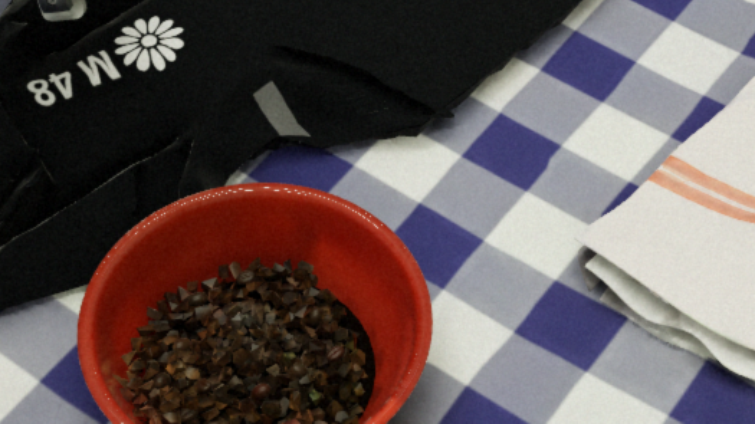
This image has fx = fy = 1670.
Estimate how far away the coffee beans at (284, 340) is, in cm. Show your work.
Physical size ≈ 11.6 cm
Endpoints: (131, 340), (369, 340)
Size in pixels = 369 - 131 = 238 px
Distance = focal length * physical size / size in pixels = 1670 * 11.6 / 238 = 81.4 cm
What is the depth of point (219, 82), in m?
0.918
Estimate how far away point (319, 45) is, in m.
0.934
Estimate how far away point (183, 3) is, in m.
0.949
